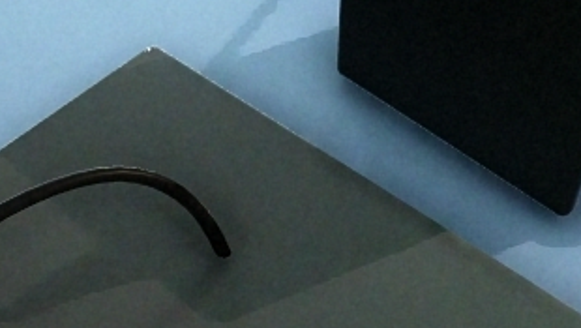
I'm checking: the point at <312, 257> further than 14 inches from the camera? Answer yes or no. no
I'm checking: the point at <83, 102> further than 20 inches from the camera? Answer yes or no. no
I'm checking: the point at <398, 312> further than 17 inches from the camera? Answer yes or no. no
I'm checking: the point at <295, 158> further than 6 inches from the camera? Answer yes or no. yes
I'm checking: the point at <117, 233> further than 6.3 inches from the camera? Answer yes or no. yes
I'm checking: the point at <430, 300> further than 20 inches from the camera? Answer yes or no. no
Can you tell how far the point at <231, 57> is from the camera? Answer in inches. 12.5 inches
